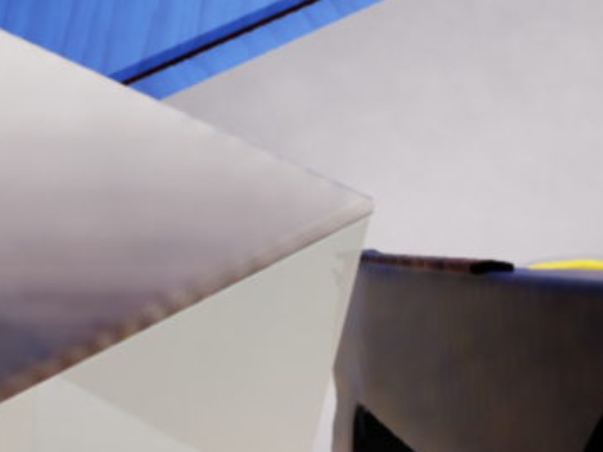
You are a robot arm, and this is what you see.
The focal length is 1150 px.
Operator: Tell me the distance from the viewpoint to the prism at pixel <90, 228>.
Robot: Roughly 6.5 cm
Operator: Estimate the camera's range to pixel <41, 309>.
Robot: Roughly 6.2 cm
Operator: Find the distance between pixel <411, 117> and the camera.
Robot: Roughly 15.0 cm
